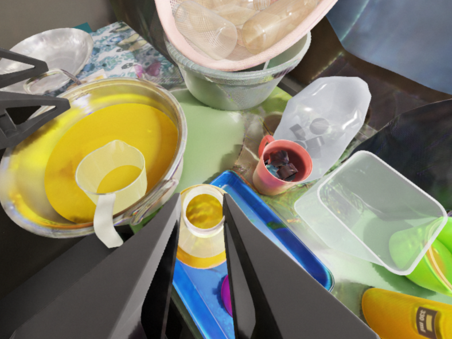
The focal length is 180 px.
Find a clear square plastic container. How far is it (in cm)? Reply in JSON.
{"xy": [369, 209], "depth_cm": 31.6}
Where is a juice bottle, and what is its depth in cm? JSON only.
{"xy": [448, 329], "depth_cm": 17.1}
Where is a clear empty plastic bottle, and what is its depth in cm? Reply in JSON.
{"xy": [202, 34], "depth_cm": 29.7}
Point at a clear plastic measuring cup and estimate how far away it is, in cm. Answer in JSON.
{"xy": [92, 167], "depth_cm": 27.1}
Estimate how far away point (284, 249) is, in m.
0.305
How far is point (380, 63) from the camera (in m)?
0.338
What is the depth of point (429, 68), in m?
0.295
